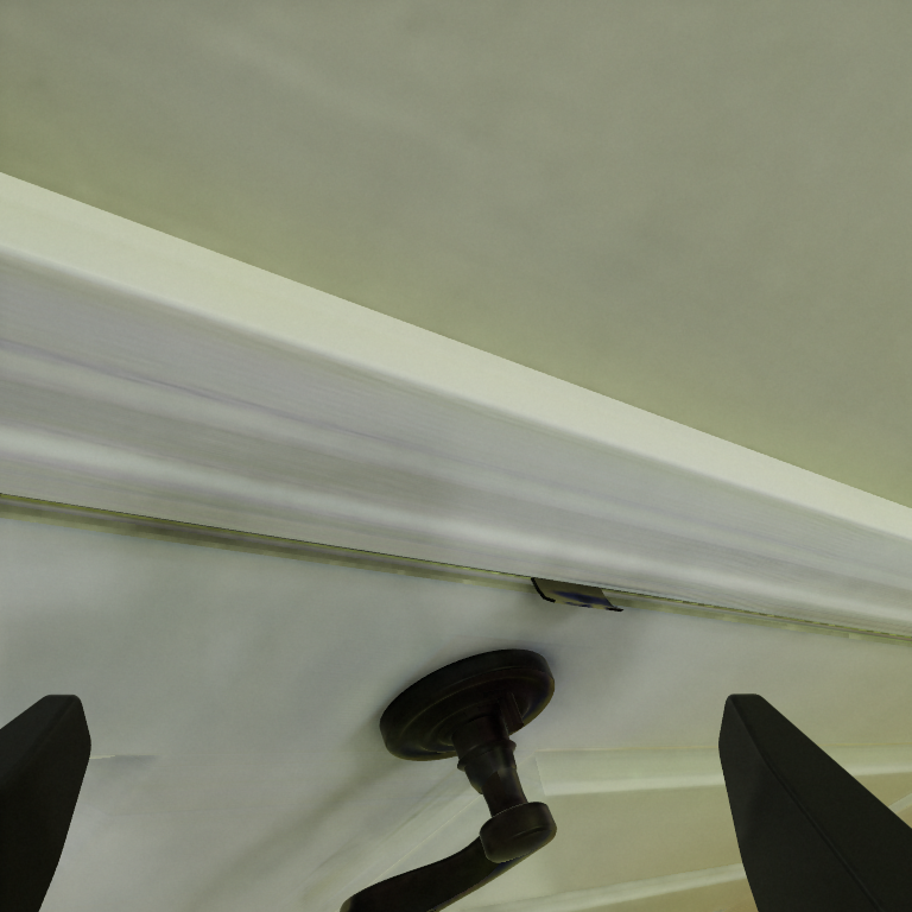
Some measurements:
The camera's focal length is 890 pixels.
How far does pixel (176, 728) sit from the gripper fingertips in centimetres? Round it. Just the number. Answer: 17
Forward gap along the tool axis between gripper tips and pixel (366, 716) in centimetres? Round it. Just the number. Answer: 14
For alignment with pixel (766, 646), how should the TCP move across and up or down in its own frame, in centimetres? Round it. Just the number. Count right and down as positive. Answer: 14, 16
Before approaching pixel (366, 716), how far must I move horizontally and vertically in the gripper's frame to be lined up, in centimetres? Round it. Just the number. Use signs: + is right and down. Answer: -2, 13
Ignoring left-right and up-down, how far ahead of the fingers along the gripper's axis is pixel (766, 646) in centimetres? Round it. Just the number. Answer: 21
